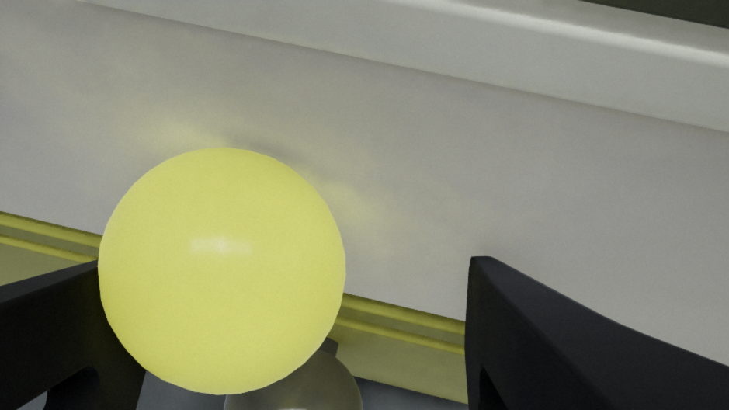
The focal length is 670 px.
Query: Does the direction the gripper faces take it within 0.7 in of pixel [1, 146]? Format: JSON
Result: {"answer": false}
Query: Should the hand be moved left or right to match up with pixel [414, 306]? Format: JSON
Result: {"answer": "right"}
